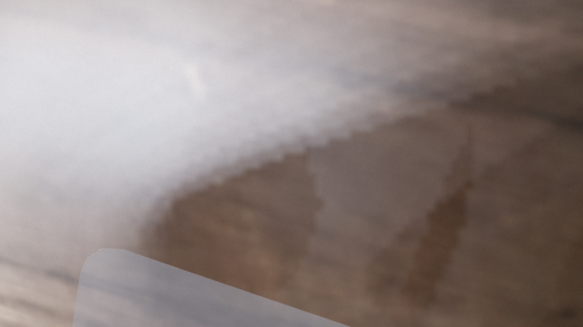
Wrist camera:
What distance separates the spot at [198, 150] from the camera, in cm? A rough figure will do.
Estimated at 9 centimeters.

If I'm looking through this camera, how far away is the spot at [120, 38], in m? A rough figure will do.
Estimated at 0.09 meters.

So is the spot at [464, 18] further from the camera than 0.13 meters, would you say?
no

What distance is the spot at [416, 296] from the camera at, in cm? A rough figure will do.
About 9 centimeters from the camera.

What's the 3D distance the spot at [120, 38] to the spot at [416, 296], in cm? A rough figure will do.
It's about 5 centimeters.

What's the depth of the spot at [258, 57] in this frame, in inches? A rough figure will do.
The spot at [258, 57] sits about 3 inches away.

